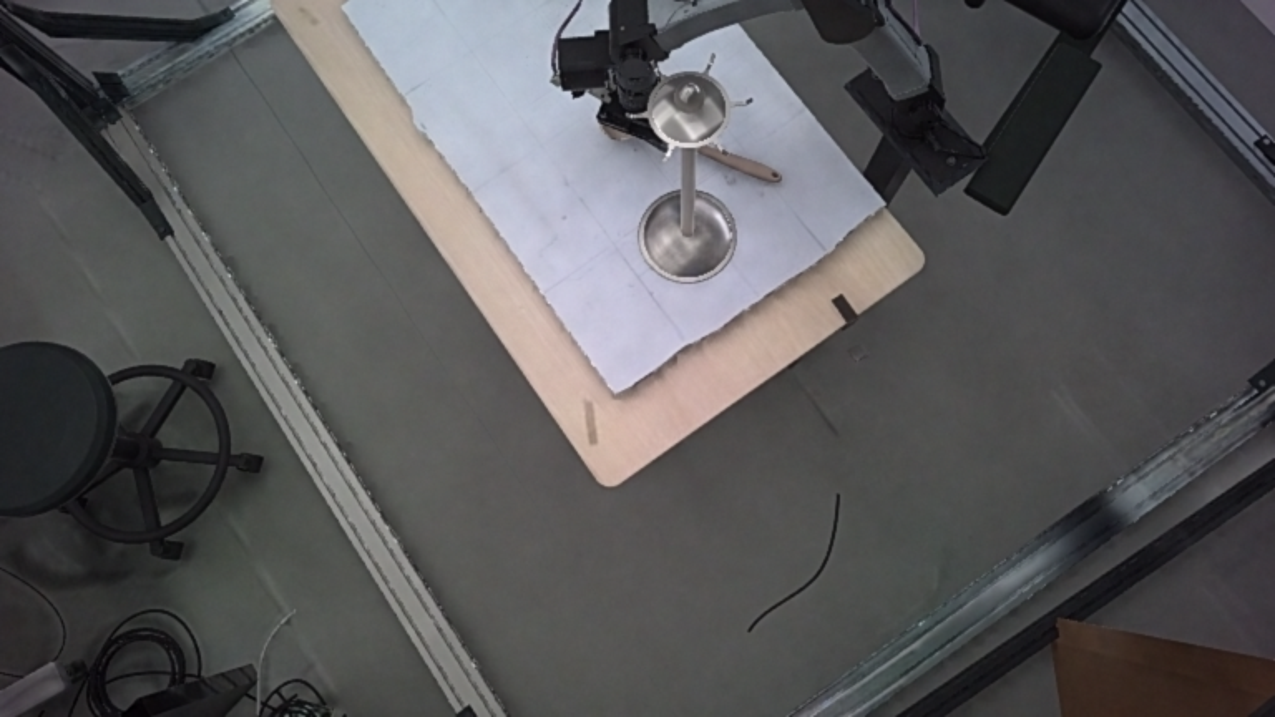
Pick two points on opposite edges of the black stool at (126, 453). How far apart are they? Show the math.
True size ≈ 37.1 cm
Edge pixels: (116, 542), (136, 365)
Size in the image = √((136 - 116)² + (542 - 365)²) = 178 px
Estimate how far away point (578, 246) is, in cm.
131.3
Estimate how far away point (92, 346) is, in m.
1.979
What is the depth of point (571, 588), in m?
1.837
